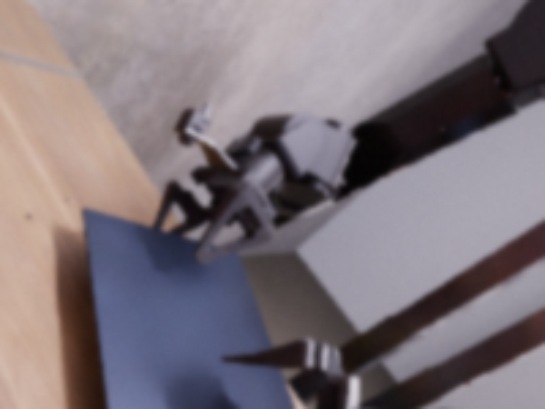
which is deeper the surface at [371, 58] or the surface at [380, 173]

the surface at [371, 58]

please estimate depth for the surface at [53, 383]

42 centimeters

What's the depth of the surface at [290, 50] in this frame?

177 centimeters

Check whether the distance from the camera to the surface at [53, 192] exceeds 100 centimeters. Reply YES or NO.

NO

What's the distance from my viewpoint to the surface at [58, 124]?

74 centimeters

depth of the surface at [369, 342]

96 centimeters

